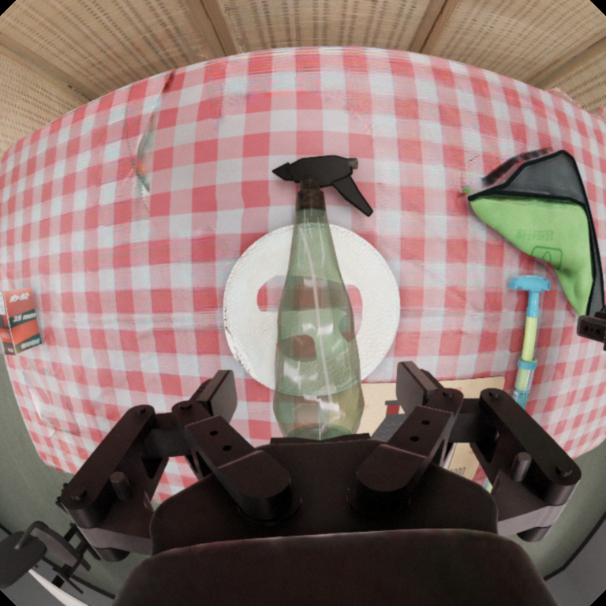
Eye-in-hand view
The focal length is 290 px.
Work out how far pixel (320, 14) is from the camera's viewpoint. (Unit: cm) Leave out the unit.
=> 39.7
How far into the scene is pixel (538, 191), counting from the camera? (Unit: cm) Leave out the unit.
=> 28.3
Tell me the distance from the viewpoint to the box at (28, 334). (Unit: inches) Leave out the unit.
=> 12.8
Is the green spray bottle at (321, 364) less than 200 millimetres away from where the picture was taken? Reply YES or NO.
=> NO
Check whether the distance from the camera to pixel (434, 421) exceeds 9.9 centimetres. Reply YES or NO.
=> NO
